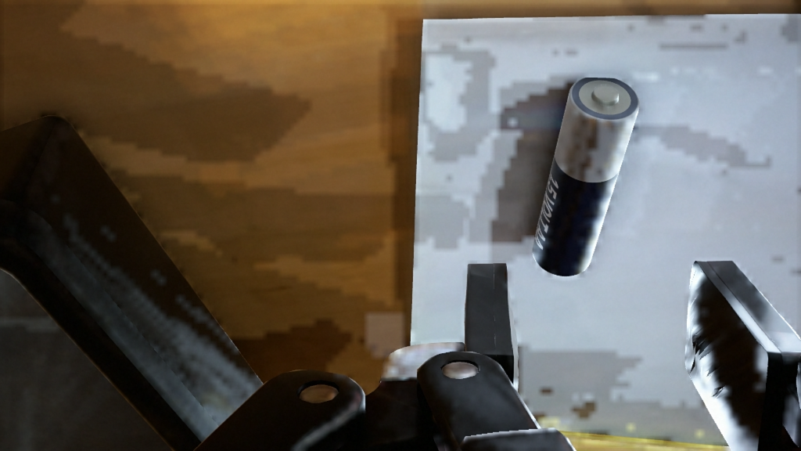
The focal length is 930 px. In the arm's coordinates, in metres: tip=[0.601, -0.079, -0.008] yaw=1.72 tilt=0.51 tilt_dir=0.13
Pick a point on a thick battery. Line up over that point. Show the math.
Thick battery: at (594, 120)
Going straight down, the gripper lands at: (567, 162)
Gap right in the picture ≈ 0.003 m
Gap up in the picture ≈ 0.013 m
Picture right, in the arm's axes = (cos(yaw), sin(yaw)) = (cos(1.72), sin(1.72)) = (-0.149, 0.989)
Picture up, in the arm's axes = (-sin(yaw), cos(yaw)) = (-0.989, -0.149)
Move = gap right × picture right + gap up × picture up = 0.003 × (-0.149, 0.989) + 0.013 × (-0.989, -0.149) = (-0.013, 0.001) m
New position = tip + move = (0.601, -0.079) + (-0.013, 0.001) = (0.588, -0.078) m
Distance to move = √((-0.013)² + 0.001²) = 0.013 m
Already lined up (within 0.02 m)? 0.013 < 0.02, so yes
